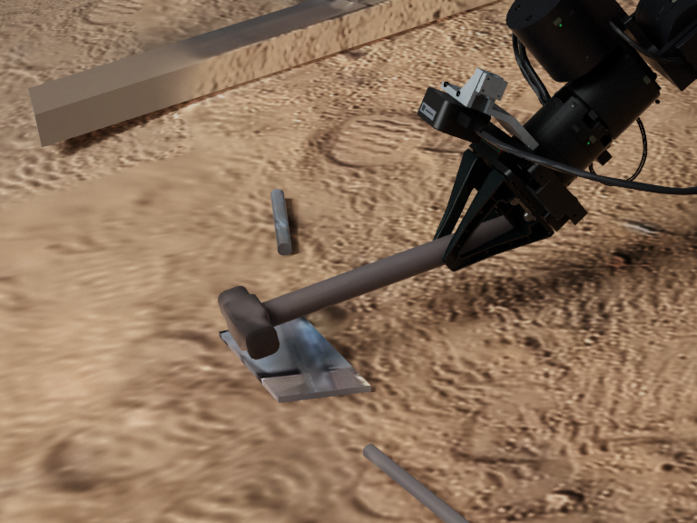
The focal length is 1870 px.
How far off is the dark grey hammer at [253, 317] from whoever took this picture, in meters? Reply in plain English.
Roughly 1.36 meters.
From the camera, how far is point [244, 296], in meters? Reply in plain English.
Depth: 1.39 meters.
Find the depth of the grey metal rod at [382, 460]. [meters] Reply in plain English.
Estimated at 1.26 meters.
Checking: how far is point [605, 42] from my camera right now, in meters? Reply in plain English.
Close to 1.38 meters.
How far does the camera sit from point [300, 354], in meters? Reply in plain English.
Maybe 1.41 meters.
